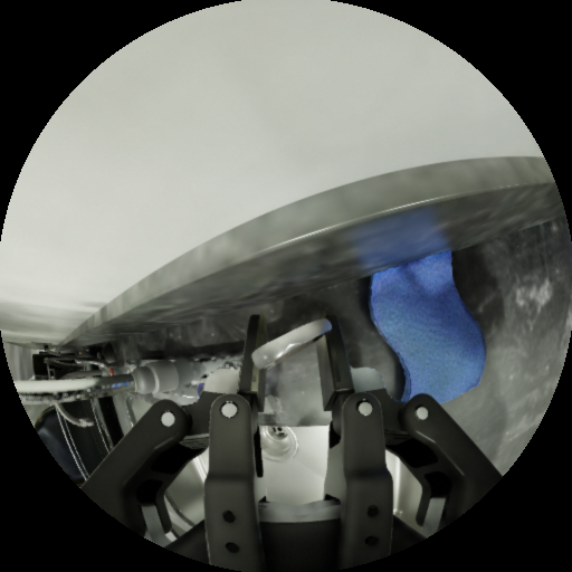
Prompt: How far back from the lens is the blue sponge located at 430,337?
Response: 4.1 inches.

Prompt: How far back from the lens is the point at 307,497?
Response: 9.7 inches.

Prompt: How far back from the lens is the faucet handle located at 284,350?
Response: 2.0 inches.

Prompt: How far back from the lens is the point at 215,404?
Response: 1.9 inches.

Prompt: How far back from the lens is the point at 364,306?
Response: 5.7 inches.

